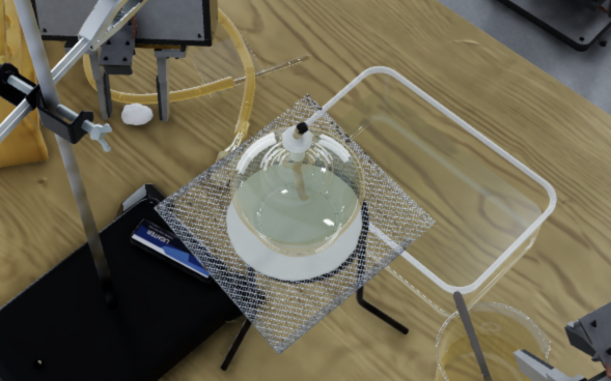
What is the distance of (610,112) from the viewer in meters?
1.521

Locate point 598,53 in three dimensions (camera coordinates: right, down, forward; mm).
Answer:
(381, -179, 1568)

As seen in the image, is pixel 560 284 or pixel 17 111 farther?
pixel 560 284

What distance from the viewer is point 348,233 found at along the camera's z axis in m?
0.864

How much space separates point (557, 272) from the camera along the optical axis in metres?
1.000

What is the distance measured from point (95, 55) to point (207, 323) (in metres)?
0.256

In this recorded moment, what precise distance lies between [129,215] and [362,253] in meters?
0.246

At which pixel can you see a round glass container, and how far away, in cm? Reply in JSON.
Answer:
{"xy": [286, 191], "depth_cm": 79.8}

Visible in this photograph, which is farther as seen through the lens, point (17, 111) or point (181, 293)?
point (181, 293)

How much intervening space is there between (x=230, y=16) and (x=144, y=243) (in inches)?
10.83

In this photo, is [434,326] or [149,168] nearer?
[434,326]

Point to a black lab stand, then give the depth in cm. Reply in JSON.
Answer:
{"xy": [109, 304], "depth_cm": 96.0}

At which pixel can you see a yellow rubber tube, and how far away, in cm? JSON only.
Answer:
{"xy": [248, 72], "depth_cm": 109.0}

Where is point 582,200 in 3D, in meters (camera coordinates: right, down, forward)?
(0.237, 0.008, 1.034)

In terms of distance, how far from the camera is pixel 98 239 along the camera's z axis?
87.2cm

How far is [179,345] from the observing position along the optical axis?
0.953m

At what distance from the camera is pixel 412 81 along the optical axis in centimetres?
110.3

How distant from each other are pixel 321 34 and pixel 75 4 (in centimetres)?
25.4

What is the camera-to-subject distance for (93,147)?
3.527ft

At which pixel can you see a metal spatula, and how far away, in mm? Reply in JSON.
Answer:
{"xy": [465, 318], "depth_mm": 889}

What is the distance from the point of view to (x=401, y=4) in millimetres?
1150
